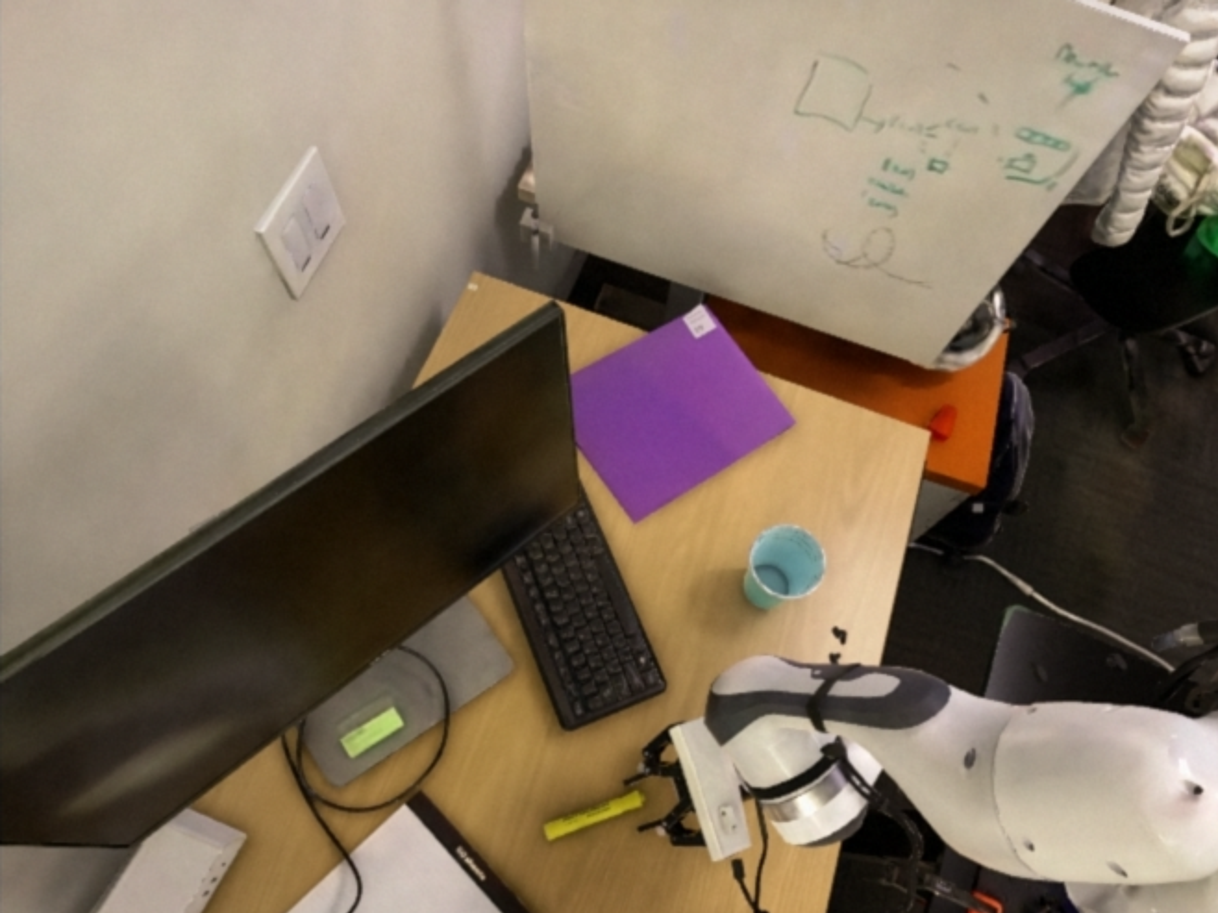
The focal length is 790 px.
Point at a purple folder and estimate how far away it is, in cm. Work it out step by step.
Position in the image: (689, 417)
Edge pixels: (587, 459), (747, 360)
Span in the image = √((747 - 587)² + (459 - 360)²) = 188 px
True span ≈ 28.7 cm
Depth = focal length × true span / span in the image = 790 × 28.7 / 188 = 120.6 cm
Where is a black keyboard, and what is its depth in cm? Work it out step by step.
Position in the image: (608, 636)
Edge pixels: (522, 629), (625, 585)
Span in the image = √((625 - 522)² + (629 - 585)²) = 112 px
True span ≈ 14.2 cm
Depth = focal length × true span / span in the image = 790 × 14.2 / 112 = 100.2 cm
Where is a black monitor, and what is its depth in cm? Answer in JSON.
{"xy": [132, 730], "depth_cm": 58.1}
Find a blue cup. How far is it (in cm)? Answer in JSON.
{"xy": [776, 580], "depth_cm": 108.8}
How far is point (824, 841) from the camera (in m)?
0.700
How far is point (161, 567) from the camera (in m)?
0.479
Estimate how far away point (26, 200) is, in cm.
52.7
